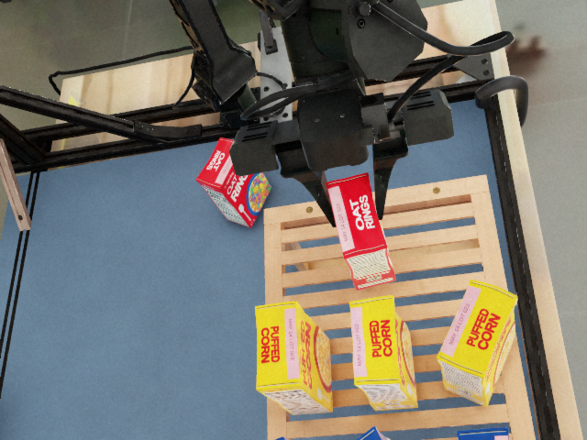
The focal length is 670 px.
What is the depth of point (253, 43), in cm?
113.1
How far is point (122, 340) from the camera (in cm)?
95.6
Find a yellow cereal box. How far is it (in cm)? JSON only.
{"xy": [298, 360], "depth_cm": 56.8}
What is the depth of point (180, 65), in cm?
115.3
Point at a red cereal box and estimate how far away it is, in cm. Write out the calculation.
Location: (370, 253)
Endpoints: (338, 237), (382, 226)
Size in pixels = sqrt((382 - 338)**2 + (237 - 226)**2) = 45 px
True size ~ 3.9 cm
Distance from the camera = focal length * true size / size in pixels = 670 * 3.9 / 45 = 58.1 cm
